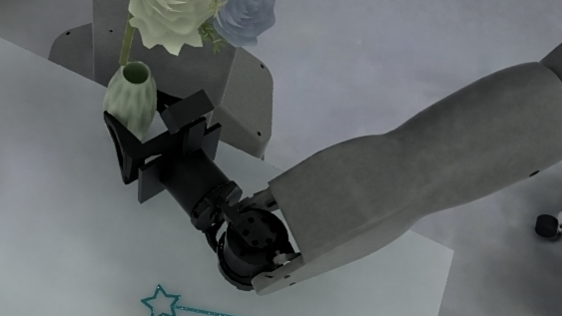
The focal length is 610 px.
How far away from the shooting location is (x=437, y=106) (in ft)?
1.953

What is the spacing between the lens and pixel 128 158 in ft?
1.998

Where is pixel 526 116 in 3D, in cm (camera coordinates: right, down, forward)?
(21.3, -3.6, 56.1)

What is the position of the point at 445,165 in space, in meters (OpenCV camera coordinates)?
(0.145, 0.008, 0.565)

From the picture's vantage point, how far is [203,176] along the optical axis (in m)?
0.612

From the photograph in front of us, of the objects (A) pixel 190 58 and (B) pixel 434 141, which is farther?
(A) pixel 190 58

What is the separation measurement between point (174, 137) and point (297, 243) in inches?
6.78

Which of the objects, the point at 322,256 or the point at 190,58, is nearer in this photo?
the point at 322,256

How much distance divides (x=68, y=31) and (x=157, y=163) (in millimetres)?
802

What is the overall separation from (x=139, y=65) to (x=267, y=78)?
73.9 centimetres

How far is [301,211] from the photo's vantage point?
576 mm

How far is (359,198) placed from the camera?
0.563 metres

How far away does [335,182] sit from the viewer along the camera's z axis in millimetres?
574

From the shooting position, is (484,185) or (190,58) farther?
(190,58)

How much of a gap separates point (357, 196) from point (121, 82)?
265 millimetres

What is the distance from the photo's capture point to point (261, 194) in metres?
0.608

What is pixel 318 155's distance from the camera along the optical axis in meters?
0.589
